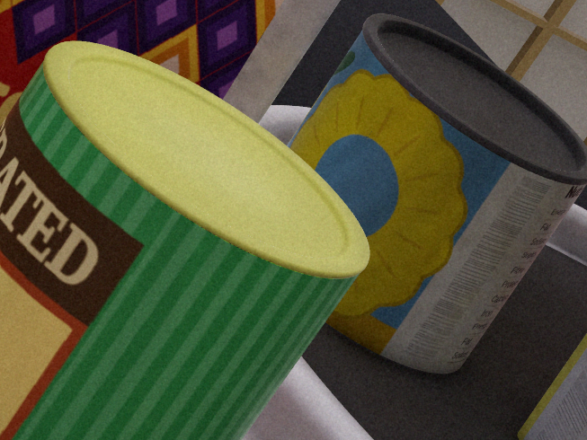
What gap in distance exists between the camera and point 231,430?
58.7 cm

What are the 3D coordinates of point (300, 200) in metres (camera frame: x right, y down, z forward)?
(0.001, -0.003, 0.601)

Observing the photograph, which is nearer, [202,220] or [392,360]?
[202,220]

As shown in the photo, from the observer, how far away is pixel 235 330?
1.871 feet

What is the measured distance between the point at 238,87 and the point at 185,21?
16.5cm

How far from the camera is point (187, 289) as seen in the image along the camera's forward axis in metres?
0.56

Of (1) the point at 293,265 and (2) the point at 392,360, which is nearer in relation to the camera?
(1) the point at 293,265

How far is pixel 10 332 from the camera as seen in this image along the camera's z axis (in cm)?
57.0

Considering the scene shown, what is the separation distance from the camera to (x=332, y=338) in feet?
2.64

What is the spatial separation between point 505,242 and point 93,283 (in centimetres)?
25.6

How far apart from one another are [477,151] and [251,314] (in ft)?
0.76

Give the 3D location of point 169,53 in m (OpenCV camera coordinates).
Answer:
(-0.023, -0.031, 0.663)

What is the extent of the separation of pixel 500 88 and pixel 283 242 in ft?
0.92

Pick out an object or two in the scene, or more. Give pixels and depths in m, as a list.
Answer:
- green yellow container [75,233]: 0.565 m

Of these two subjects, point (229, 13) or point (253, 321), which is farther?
point (229, 13)

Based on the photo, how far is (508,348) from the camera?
874mm

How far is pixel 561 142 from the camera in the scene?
2.755 feet

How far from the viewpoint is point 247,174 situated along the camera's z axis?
59.6cm
